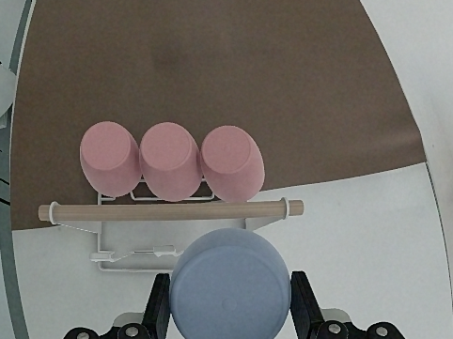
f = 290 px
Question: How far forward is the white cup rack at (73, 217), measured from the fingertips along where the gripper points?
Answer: around 3.6 in

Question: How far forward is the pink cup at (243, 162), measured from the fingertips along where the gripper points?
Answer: around 6.1 in

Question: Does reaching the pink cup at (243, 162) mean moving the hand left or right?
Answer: right

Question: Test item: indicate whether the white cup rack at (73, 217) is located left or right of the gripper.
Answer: left

